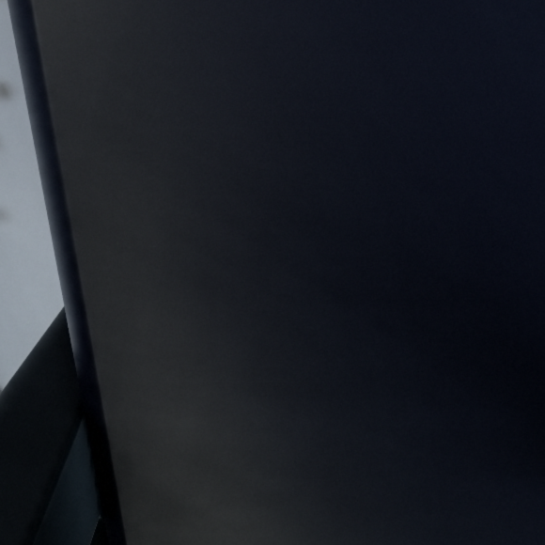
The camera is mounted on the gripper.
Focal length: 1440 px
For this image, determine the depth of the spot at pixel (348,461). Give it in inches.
3.4 inches.
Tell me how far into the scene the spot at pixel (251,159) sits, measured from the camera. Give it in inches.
2.7 inches.
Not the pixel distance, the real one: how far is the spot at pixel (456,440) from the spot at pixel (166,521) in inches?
0.8 inches.
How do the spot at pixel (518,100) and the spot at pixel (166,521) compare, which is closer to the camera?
The spot at pixel (518,100).
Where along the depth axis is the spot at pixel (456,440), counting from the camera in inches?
3.3 inches.
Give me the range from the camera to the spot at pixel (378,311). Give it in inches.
3.0 inches.
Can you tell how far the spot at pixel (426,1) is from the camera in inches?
2.4 inches.
